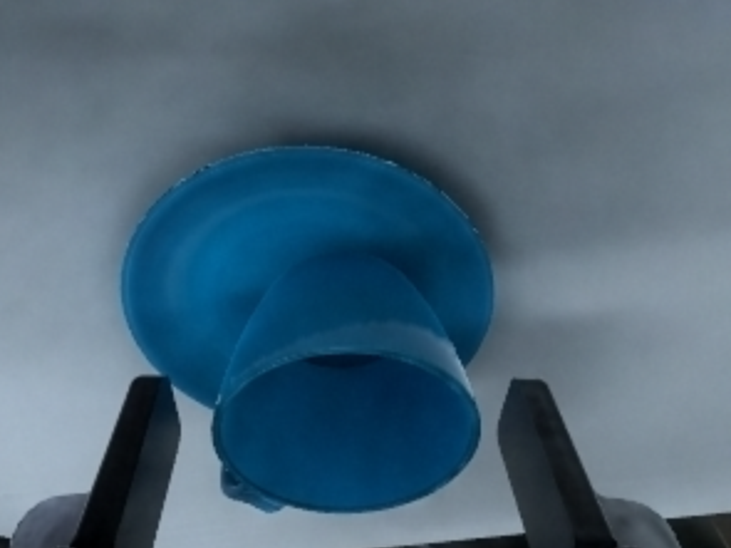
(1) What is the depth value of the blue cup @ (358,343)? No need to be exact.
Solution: 10 centimeters
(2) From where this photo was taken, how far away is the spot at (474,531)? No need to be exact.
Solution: 24 centimeters
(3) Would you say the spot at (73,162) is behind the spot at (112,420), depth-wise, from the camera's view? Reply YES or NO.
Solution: NO
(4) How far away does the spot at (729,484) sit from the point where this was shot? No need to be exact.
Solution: 23 centimeters
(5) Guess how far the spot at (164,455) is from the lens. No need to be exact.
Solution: 12 centimeters
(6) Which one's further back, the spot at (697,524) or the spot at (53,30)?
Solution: The spot at (697,524)
